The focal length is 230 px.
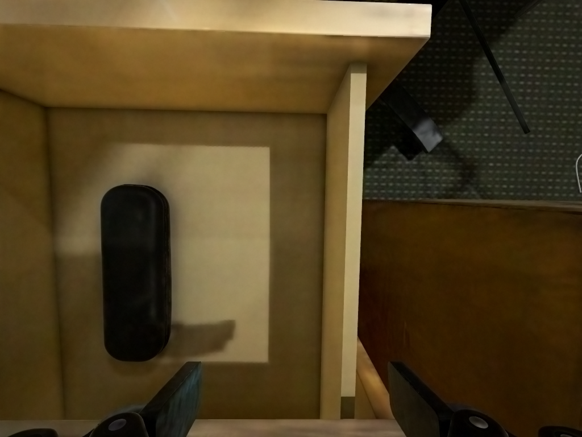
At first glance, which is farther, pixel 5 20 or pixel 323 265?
pixel 323 265

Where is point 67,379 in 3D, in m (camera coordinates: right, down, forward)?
(-0.262, 0.188, 0.270)

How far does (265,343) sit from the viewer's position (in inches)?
10.69

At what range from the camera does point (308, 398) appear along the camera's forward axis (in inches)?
10.93

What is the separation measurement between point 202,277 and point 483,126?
3.332 feet

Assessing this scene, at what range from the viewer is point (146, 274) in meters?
0.224

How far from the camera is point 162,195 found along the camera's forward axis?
0.238 meters

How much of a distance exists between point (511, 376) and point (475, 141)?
2.890 feet

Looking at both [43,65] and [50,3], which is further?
[43,65]

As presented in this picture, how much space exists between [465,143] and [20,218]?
108.0 centimetres

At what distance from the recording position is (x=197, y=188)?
0.257 m

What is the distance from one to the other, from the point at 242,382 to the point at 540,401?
26.5 centimetres

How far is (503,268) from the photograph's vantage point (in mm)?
178

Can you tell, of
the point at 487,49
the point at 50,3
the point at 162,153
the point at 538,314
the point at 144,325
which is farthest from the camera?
the point at 487,49

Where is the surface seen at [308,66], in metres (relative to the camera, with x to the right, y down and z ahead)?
(0.013, -0.110, 0.167)

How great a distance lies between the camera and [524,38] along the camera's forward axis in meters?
0.778

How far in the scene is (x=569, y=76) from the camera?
79.0 cm

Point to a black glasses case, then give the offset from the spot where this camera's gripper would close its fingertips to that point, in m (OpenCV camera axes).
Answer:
[126, 239], offset (-0.160, -0.057, 0.103)
